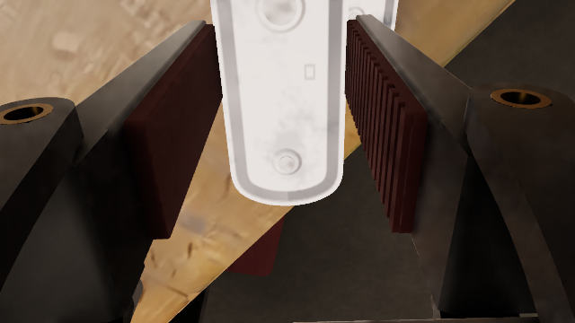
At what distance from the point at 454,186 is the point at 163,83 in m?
0.05

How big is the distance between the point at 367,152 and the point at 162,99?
0.04m

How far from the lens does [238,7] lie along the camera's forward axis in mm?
116

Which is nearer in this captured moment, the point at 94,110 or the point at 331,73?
the point at 94,110

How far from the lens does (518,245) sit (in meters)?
0.03

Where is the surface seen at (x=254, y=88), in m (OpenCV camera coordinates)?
(-0.010, -0.022, 0.127)

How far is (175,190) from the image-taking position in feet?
0.24

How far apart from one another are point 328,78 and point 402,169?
0.07m

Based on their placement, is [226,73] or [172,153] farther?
[226,73]

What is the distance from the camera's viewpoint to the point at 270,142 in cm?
13.6

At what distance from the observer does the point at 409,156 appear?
61mm

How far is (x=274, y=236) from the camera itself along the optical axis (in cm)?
114.2

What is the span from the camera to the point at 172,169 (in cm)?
7.2

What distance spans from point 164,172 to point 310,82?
6.9cm

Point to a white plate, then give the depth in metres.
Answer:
(282, 76), 0.125 metres

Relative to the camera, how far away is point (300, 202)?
14.6 cm

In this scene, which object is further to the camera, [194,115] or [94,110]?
[194,115]

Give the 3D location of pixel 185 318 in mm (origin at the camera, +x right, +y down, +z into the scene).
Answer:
(-162, 249, 669)
